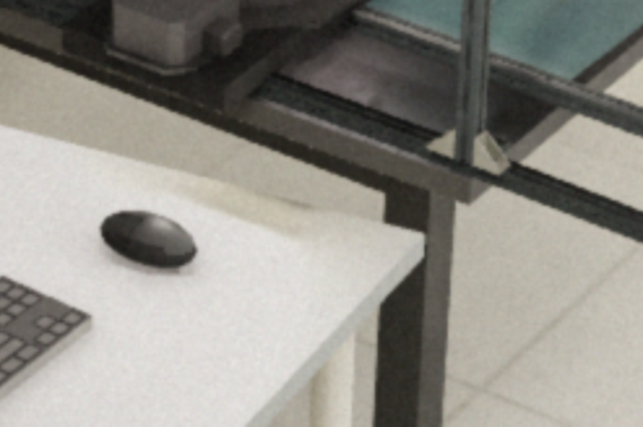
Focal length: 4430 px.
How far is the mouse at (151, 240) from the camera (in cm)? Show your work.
Actual size ≈ 9.2 cm
Edge pixels: (101, 223), (196, 255)
Size in pixels = √((196 - 101)² + (255 - 223)²) = 100 px
Depth = focal length · actual size / size in pixels = 4430 · 9.2 / 100 = 407.6 cm
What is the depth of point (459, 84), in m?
3.964
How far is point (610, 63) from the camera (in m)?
4.201
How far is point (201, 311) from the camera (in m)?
3.850
